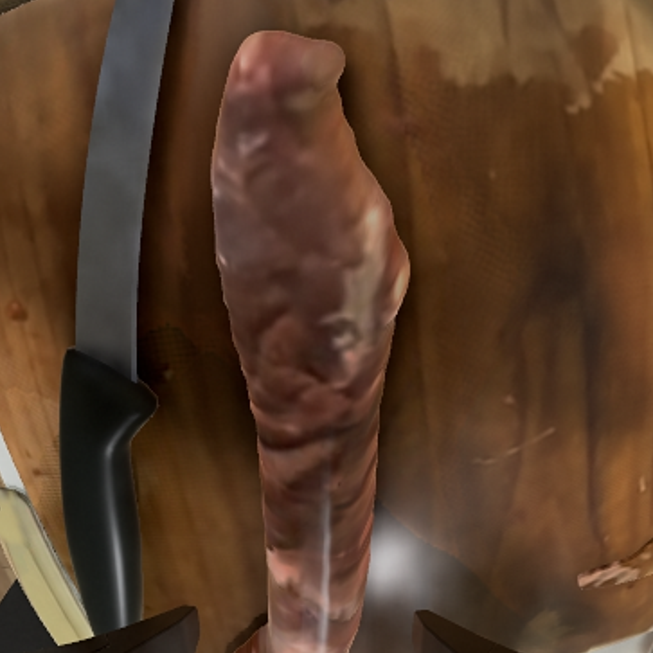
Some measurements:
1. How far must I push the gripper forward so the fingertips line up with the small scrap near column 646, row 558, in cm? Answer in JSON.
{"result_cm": 3.7}
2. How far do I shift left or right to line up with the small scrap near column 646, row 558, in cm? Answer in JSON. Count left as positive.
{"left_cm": -13.6}
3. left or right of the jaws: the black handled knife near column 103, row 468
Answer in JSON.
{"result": "left"}
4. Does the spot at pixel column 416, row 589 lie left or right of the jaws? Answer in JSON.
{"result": "right"}
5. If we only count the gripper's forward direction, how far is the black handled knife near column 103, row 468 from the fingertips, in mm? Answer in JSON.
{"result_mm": 17}
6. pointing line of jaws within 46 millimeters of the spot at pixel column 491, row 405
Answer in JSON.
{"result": false}
